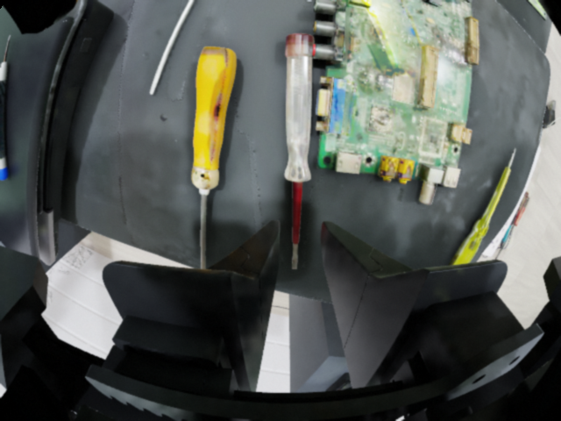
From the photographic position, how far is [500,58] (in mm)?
97

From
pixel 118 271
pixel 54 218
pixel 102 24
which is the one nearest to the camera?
pixel 118 271

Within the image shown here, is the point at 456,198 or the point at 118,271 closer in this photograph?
the point at 118,271

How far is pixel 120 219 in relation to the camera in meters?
0.160

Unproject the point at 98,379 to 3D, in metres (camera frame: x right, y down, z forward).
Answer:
(-0.031, 0.029, 0.025)

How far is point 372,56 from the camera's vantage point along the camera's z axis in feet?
0.353

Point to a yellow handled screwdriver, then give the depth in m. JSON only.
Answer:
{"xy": [211, 117], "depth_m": 0.112}

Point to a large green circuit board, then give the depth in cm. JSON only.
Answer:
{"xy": [381, 98], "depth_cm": 11.8}

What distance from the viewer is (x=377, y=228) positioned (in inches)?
6.18

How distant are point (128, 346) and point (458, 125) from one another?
0.183 metres

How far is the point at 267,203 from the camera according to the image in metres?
0.151

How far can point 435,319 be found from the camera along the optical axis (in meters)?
0.036

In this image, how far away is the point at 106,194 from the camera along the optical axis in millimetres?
149

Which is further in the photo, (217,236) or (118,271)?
(217,236)

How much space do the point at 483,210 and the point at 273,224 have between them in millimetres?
181

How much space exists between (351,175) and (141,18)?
6.81 inches

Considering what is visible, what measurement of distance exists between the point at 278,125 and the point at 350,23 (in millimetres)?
75

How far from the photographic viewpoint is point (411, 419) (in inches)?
1.31

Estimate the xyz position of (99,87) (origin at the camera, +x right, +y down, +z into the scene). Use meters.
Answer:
(-0.126, -0.086, 0.116)
